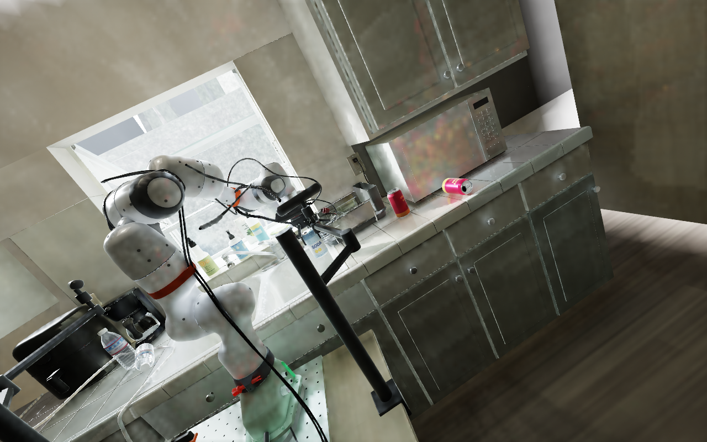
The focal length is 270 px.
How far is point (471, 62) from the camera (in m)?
1.125
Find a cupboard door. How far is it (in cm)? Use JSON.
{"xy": [374, 39], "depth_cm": 101.0}
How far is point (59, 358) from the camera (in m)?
1.108
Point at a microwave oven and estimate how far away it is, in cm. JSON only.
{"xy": [417, 161], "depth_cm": 120.0}
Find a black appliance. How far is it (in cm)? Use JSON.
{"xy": [116, 309], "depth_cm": 122.6}
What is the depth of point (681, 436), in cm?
91.1
